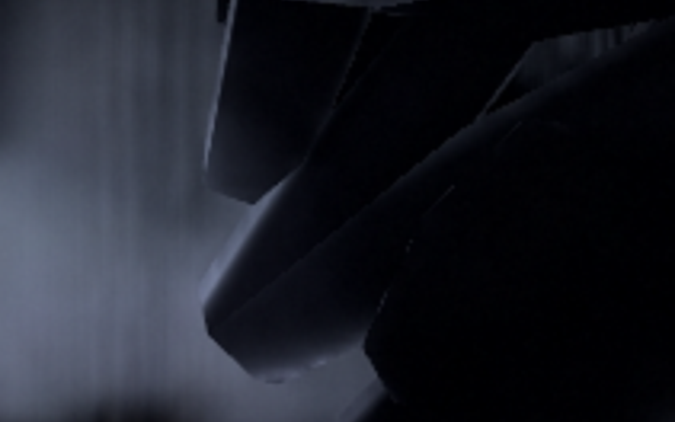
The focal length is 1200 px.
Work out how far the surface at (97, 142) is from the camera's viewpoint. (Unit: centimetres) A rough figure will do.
around 3 cm

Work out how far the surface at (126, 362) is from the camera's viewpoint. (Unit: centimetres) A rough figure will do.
around 3 cm

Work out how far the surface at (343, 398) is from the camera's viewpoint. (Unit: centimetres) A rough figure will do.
around 3 cm

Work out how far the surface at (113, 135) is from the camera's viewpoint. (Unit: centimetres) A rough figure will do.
around 3 cm

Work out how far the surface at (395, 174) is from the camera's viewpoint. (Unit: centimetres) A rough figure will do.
around 3 cm

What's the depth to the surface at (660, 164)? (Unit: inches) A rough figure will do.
around 1 in

